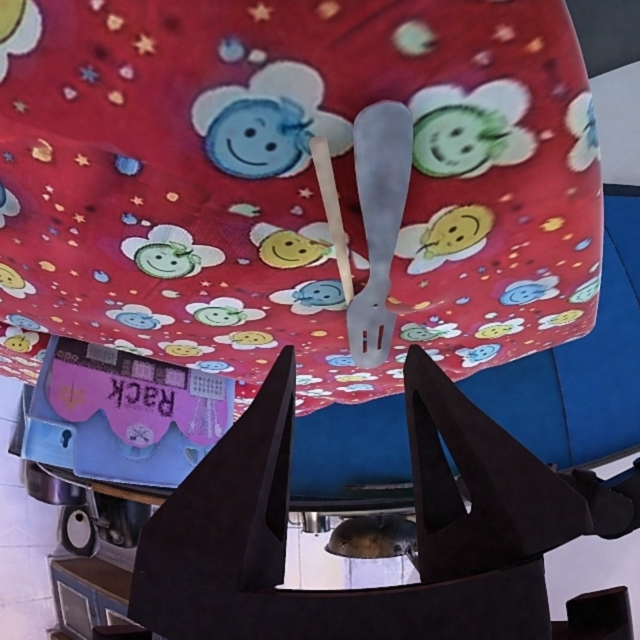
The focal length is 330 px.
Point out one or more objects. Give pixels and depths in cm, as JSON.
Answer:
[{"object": "grey utensil", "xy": [383, 203], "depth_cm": 9.2}]

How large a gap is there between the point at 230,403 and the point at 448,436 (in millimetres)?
275

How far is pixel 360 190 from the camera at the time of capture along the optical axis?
86mm

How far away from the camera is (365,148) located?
74mm

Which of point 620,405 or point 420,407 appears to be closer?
point 420,407

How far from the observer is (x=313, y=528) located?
1.006 metres

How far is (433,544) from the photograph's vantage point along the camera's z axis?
0.251 feet

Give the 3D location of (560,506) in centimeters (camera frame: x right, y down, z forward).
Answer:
(4.5, 3.5, 4.3)

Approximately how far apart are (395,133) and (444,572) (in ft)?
0.379

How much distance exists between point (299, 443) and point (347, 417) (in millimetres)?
134

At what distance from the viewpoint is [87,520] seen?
41.10 inches

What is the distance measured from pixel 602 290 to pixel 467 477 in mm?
1056

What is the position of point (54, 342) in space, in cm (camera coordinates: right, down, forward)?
(-21.6, 1.8, 20.7)

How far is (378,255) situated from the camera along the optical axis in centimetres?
11.5

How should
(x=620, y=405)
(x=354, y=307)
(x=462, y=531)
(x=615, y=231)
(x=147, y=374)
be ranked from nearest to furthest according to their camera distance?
1. (x=462, y=531)
2. (x=354, y=307)
3. (x=147, y=374)
4. (x=620, y=405)
5. (x=615, y=231)

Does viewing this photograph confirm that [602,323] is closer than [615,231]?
Yes

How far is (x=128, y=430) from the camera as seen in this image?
22.4 cm

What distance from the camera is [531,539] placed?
0.039m
